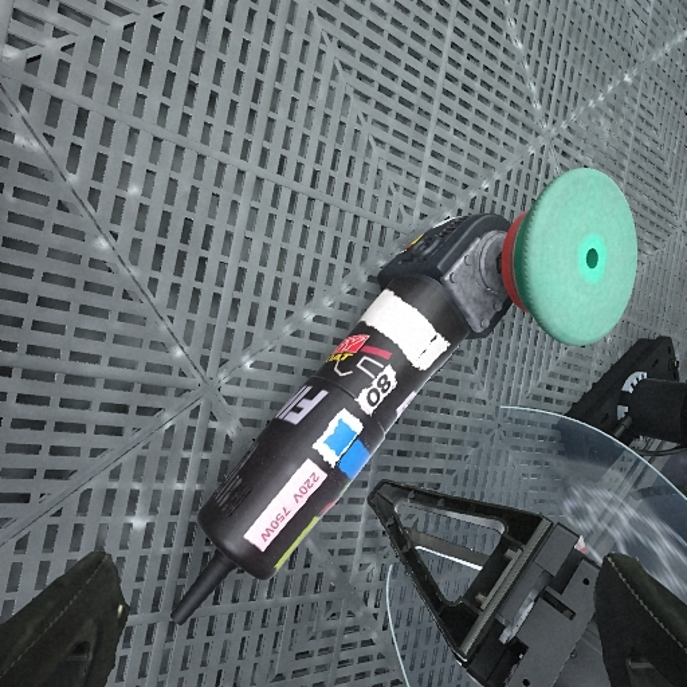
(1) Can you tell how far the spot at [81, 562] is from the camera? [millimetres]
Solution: It's roughly 90mm from the lens.
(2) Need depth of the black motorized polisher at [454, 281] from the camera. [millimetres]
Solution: Somewhere near 324mm.
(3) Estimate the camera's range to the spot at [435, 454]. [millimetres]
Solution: Close to 439mm.
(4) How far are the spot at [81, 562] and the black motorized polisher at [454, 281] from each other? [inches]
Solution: Straight line: 11in.
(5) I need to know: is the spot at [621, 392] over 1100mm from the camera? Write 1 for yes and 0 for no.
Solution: 0
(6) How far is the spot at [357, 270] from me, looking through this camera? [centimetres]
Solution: The depth is 37cm.
